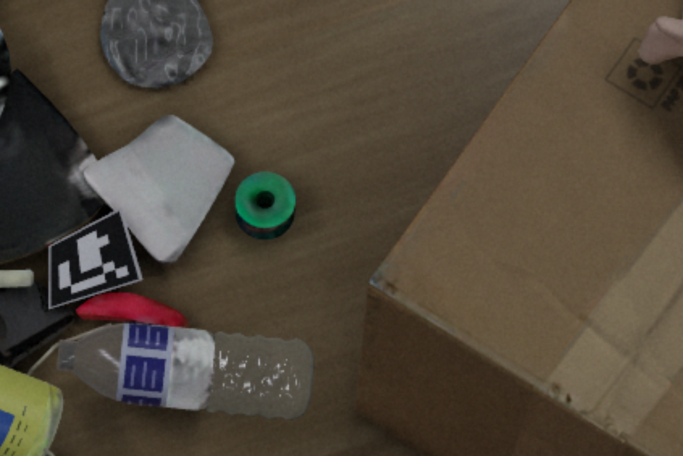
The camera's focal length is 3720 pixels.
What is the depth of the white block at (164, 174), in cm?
279.9
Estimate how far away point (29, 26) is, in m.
2.817
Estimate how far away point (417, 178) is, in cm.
276.6
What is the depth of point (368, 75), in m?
2.797
